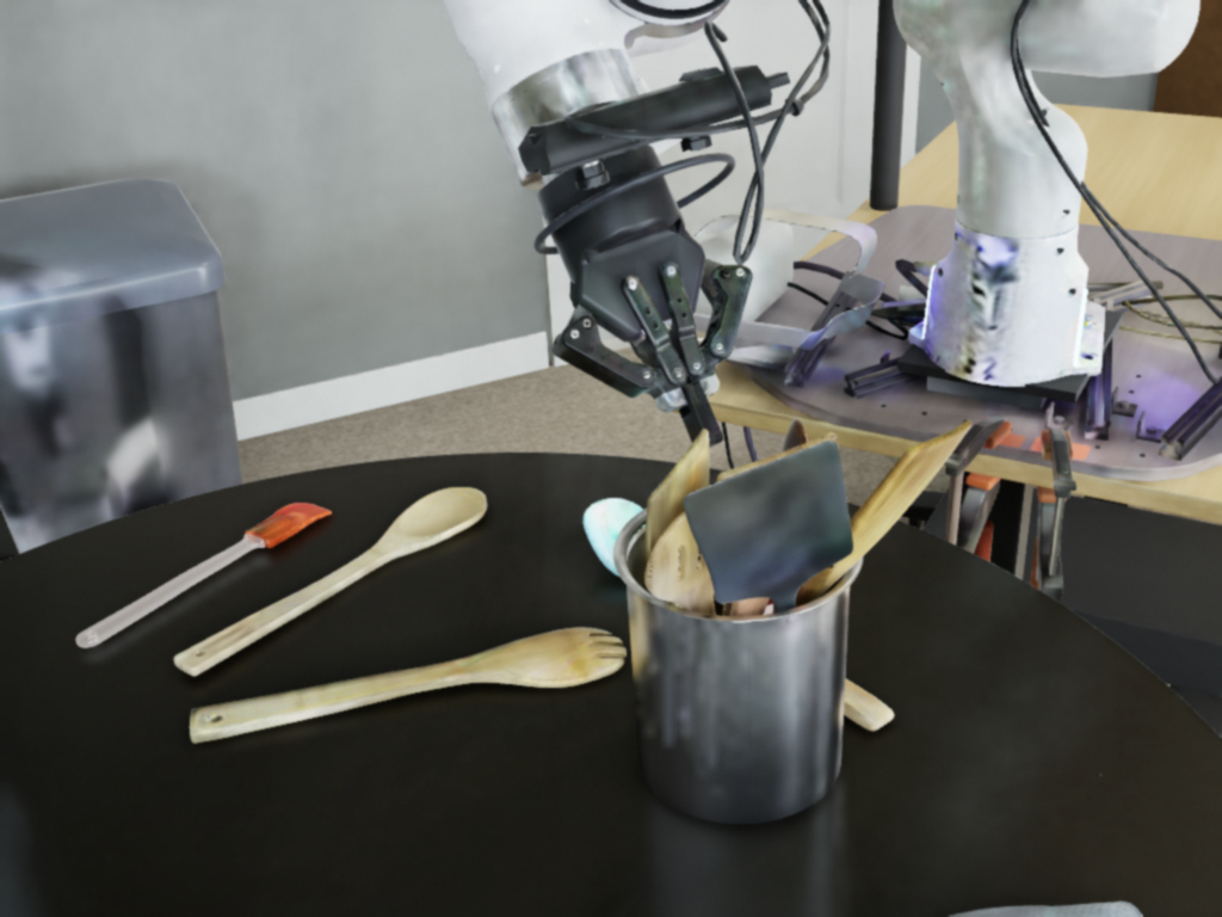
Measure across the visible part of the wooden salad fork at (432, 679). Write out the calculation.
Real size ≈ 30.0 cm
Opposite edges: (189, 720), (625, 647)
Apparent size = √((625 − 189)² + (720 − 647)²) = 442 px
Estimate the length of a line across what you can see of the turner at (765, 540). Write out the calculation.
Real size ≈ 7.6 cm
Opposite edges: (705, 562), (848, 510)
Apparent size = √((848 − 705)² + (562 − 510)²) = 152 px
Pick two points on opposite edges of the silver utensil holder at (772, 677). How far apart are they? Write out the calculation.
Real size ≈ 12.7 cm
Opposite edges: (631, 660), (844, 683)
Apparent size = √((844 − 631)² + (683 − 660)²) = 214 px
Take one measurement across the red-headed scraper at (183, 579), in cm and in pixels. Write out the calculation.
Real size ≈ 23.0 cm
Opposite edges: (76, 640), (316, 505)
Apparent size = √((316 − 76)² + (640 − 505)²) = 275 px
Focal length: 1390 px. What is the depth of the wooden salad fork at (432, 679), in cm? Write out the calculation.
Distance = focal length × real size ÷ apparent size = 1390 × 30.0 ÷ 442 = 94.3 cm
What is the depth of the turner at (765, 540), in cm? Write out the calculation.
Distance = focal length × real size ÷ apparent size = 1390 × 7.6 ÷ 152 = 69.5 cm
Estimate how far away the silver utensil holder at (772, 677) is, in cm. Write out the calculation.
Distance = focal length × real size ÷ apparent size = 1390 × 12.7 ÷ 214 = 82.5 cm
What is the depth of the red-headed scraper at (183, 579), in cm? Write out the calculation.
Distance = focal length × real size ÷ apparent size = 1390 × 23.0 ÷ 275 = 116.3 cm
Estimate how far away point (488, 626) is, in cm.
103.1
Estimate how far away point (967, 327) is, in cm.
130.8
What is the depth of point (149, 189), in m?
2.23
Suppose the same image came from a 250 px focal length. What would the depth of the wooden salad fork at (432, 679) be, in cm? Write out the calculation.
Distance = focal length × real size ÷ apparent size = 250 × 30.0 ÷ 442 = 17.0 cm
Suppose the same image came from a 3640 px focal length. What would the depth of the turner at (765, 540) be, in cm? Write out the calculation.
Distance = focal length × real size ÷ apparent size = 3640 × 7.6 ÷ 152 = 182.0 cm
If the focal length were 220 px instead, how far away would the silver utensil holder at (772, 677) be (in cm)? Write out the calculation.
Distance = focal length × real size ÷ apparent size = 220 × 12.7 ÷ 214 = 13.1 cm
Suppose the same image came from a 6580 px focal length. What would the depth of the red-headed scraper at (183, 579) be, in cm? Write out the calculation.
Distance = focal length × real size ÷ apparent size = 6580 × 23.0 ÷ 275 = 550.3 cm
